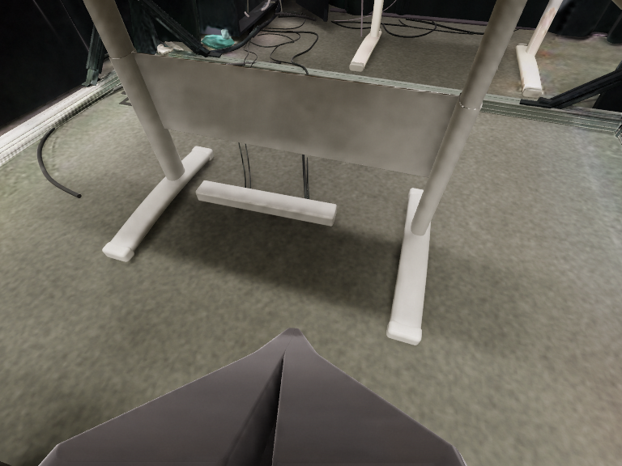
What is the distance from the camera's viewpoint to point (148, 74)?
67.8 centimetres

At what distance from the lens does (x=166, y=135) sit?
800 millimetres

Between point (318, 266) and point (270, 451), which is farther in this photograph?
point (318, 266)

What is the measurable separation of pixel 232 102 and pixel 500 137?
920 mm

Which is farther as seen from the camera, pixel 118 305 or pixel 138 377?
pixel 118 305

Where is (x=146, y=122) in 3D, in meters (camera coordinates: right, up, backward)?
(-0.391, 0.264, -0.739)

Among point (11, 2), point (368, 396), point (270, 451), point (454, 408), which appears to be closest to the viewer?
point (368, 396)

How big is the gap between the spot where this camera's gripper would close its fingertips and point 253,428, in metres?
0.07

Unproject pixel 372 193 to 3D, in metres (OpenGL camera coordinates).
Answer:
(0.179, 0.115, -0.905)

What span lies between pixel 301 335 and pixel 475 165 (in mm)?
1060

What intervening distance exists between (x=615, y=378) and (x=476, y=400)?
273 mm

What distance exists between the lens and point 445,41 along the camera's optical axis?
162.1 centimetres

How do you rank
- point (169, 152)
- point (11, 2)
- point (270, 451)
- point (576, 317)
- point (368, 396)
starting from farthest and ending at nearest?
point (11, 2), point (169, 152), point (576, 317), point (270, 451), point (368, 396)

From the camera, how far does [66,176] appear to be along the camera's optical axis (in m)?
0.98

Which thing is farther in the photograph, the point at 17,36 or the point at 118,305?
the point at 17,36

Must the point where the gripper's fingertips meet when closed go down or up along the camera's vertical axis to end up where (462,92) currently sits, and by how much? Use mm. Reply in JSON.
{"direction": "up", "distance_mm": 268}

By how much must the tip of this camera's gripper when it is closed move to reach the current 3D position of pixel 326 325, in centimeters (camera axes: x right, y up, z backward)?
(3.9, -15.8, -54.9)

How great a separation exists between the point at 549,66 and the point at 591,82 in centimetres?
50.1

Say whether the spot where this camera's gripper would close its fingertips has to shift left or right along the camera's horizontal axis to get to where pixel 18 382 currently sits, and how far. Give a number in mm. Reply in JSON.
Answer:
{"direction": "left", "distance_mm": 555}

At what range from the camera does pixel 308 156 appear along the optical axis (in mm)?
1022

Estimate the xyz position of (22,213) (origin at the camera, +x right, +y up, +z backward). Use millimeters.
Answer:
(-818, 54, -877)

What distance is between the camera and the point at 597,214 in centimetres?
83.8

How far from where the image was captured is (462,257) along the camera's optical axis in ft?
2.48

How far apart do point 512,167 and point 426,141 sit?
54.6cm

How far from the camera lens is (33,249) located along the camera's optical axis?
79.6cm

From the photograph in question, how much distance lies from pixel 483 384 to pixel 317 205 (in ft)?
1.74

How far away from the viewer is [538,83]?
48.72 inches
